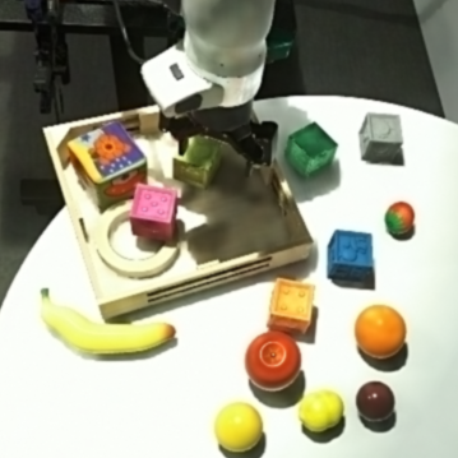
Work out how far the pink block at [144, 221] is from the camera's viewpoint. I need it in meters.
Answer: 0.865 m
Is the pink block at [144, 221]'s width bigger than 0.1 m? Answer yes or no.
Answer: no
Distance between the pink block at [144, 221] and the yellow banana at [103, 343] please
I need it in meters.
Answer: 0.168 m
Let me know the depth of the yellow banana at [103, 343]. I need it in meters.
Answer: 0.818 m
